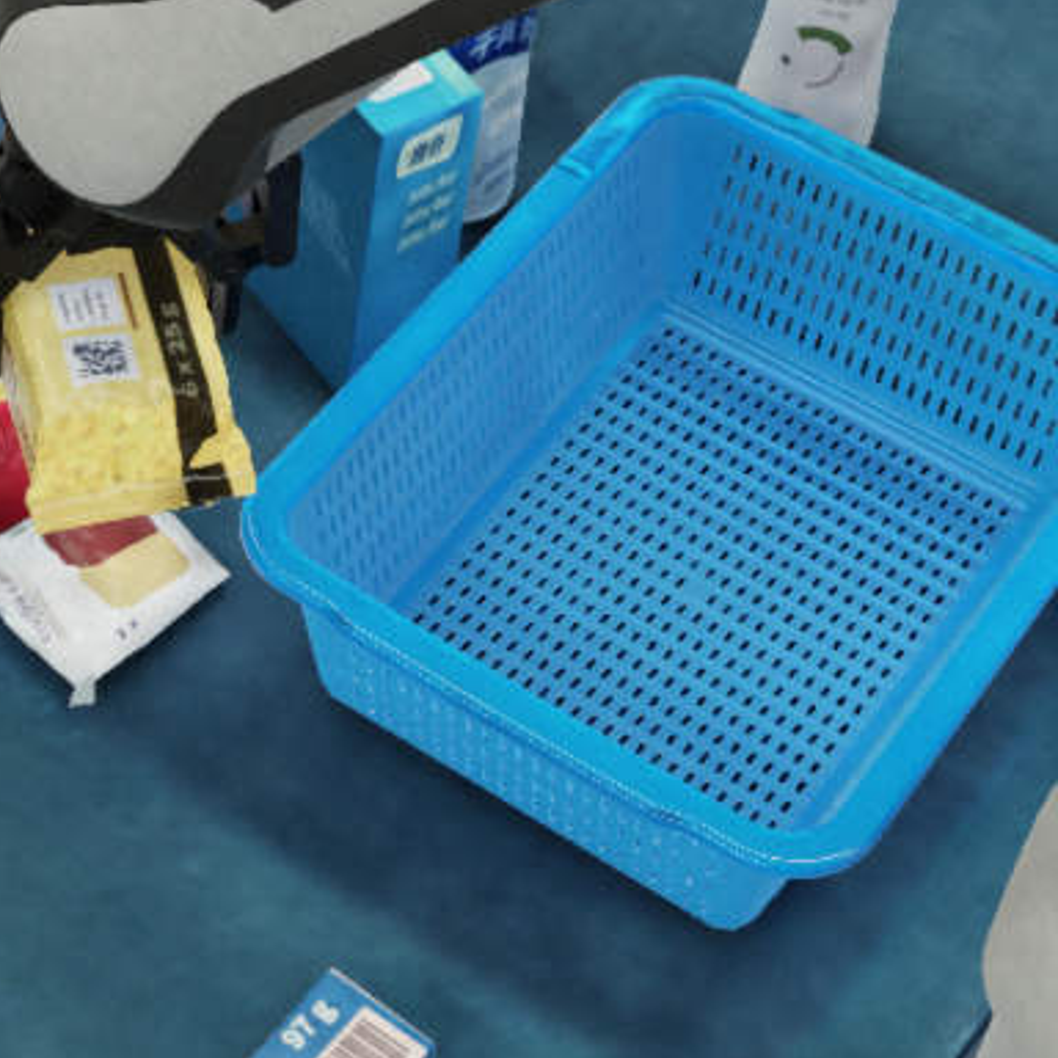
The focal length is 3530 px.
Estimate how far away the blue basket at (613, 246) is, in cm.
141.1
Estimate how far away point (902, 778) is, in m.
1.280
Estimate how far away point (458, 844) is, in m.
1.377
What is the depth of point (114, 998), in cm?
131.9
